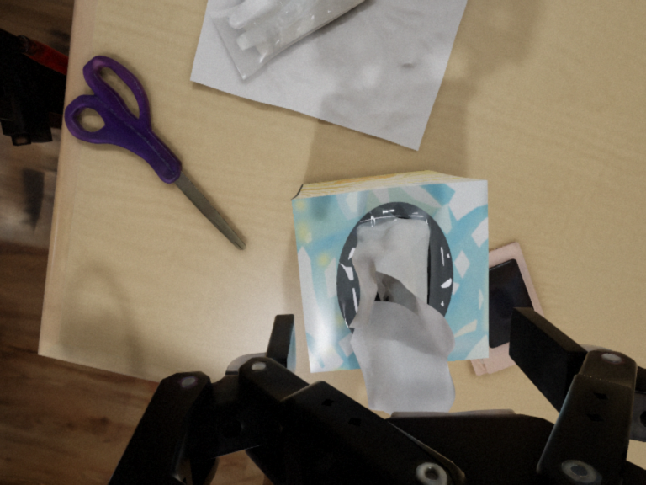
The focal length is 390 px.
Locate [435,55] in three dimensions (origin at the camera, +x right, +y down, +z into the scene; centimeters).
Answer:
(9.3, -15.5, 32.2)

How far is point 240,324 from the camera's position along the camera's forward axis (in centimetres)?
37.7

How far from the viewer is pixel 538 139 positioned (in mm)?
338

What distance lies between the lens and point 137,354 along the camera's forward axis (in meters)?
0.384

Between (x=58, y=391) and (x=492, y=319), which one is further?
(x=58, y=391)

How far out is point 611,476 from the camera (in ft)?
0.216

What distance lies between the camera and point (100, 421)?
128.3cm

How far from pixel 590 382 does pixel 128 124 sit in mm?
354

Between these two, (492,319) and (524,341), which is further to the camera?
(492,319)

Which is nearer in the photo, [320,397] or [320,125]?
[320,397]

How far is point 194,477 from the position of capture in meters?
0.101

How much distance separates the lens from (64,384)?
1.254 m

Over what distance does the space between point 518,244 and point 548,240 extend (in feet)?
0.100

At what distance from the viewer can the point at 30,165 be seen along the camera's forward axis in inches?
43.46

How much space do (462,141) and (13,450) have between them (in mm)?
1711

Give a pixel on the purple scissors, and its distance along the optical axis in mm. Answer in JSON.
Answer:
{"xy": [127, 133], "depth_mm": 329}

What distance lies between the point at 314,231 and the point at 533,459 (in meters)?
0.161

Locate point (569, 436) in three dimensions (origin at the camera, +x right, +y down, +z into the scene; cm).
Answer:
(4.8, 3.8, 7.5)
